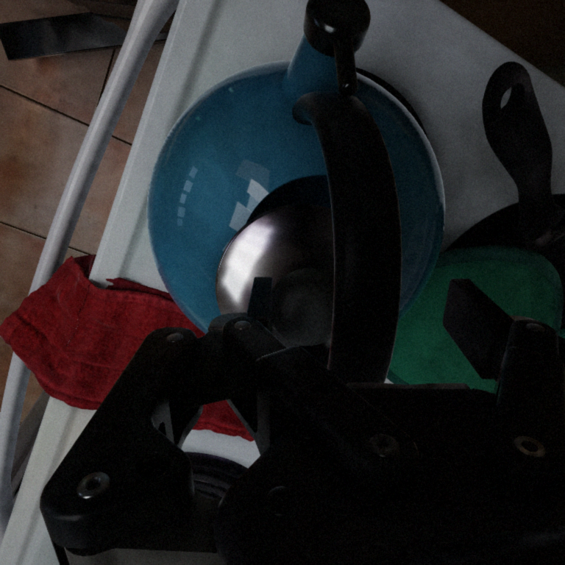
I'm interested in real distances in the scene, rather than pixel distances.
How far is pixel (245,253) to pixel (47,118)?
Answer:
About 1.147 metres.
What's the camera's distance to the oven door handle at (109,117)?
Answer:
About 0.347 metres.
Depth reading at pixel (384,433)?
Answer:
About 0.073 metres.
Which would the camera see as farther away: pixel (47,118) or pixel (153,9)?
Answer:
Pixel (47,118).
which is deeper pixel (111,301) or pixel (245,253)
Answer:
Pixel (111,301).
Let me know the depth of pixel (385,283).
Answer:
About 0.138 metres.
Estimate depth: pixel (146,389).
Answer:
About 0.090 metres.
